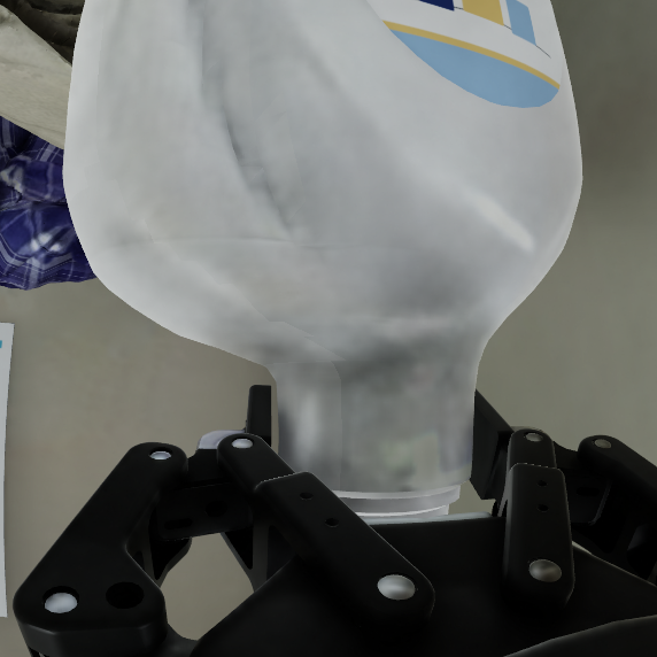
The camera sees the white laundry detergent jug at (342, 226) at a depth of 10.4 centimeters.
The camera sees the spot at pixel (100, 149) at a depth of 9.9 centimeters.
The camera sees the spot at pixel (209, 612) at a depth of 81.3 centimeters.
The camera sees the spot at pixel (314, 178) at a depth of 10.4 centimeters.
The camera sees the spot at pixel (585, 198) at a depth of 28.9 centimeters.
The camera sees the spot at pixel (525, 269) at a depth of 13.1 centimeters.
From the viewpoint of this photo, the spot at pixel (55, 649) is 5.7 centimeters away.
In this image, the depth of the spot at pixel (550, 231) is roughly 13.5 centimeters.
